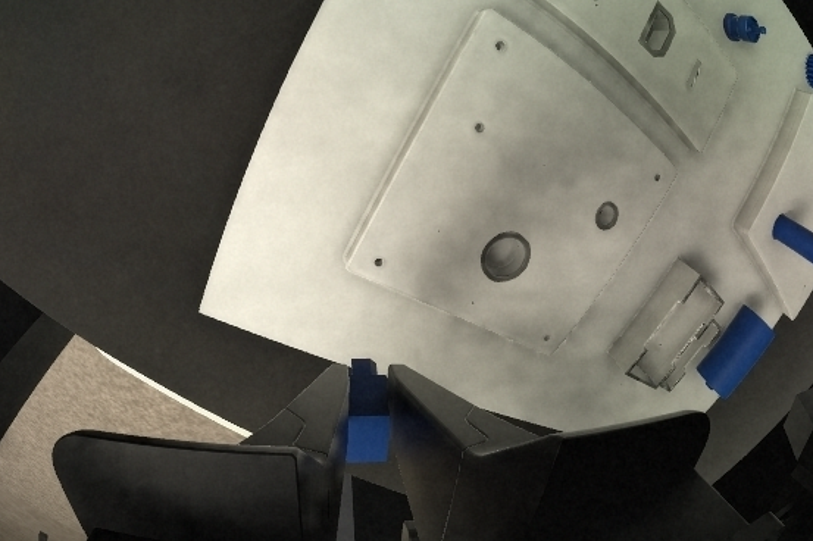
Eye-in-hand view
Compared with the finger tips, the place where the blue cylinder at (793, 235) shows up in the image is higher.
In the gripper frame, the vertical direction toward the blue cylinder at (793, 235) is up.
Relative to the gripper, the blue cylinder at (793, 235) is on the right.
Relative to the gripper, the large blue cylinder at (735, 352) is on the right.
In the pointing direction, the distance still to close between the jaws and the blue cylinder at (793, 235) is 1.8 cm.
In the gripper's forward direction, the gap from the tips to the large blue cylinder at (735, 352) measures 4.5 cm.
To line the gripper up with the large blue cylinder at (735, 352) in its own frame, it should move 24.5 cm to the right and 3.0 cm down.
